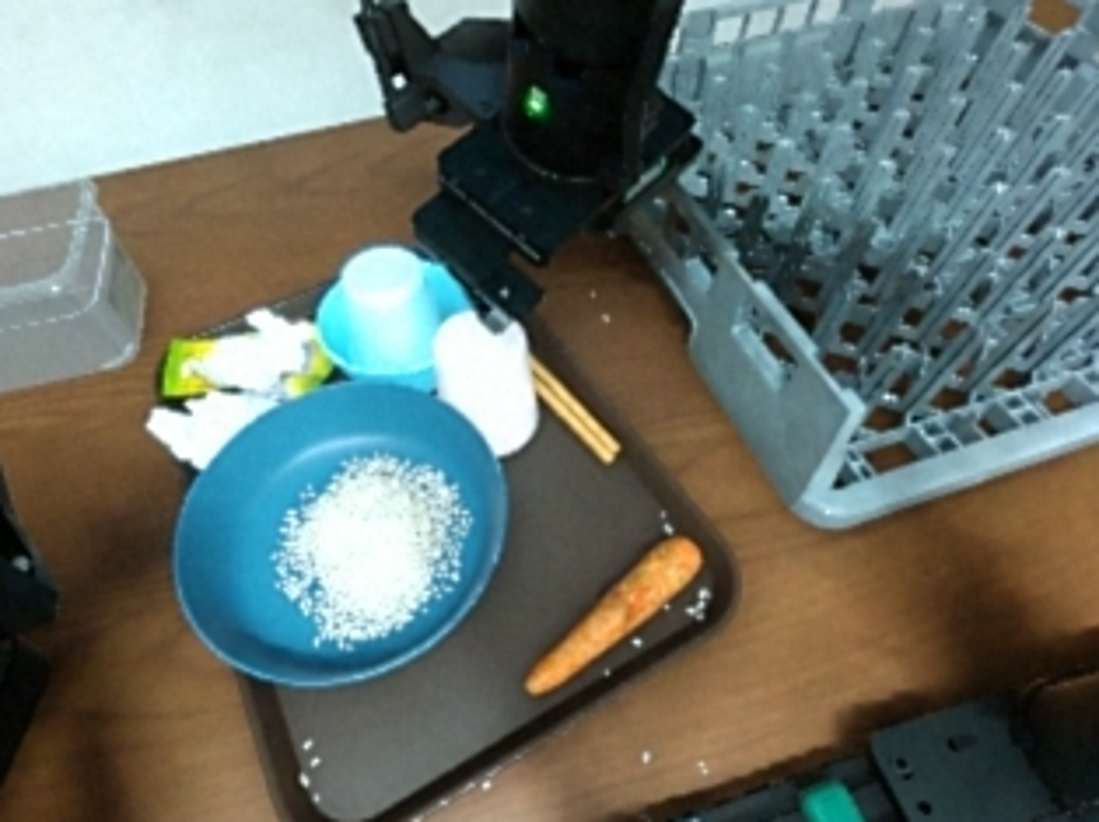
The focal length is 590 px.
Which object has the greater depth, the blue plate @ x=348, y=421 or the orange carrot @ x=684, y=557?
Options: the orange carrot | the blue plate
the blue plate
How broad is the blue plate @ x=348, y=421?
Options: 13.2 inches | 8.0 inches
8.0 inches
